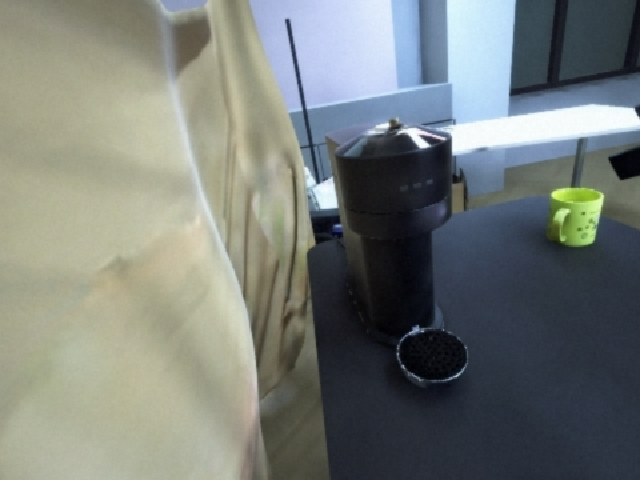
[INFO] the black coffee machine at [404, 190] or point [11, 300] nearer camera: point [11, 300]
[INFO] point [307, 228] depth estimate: 103.2 centimetres
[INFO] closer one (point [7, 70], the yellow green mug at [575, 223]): point [7, 70]
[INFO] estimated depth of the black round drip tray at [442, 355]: 39.1 centimetres
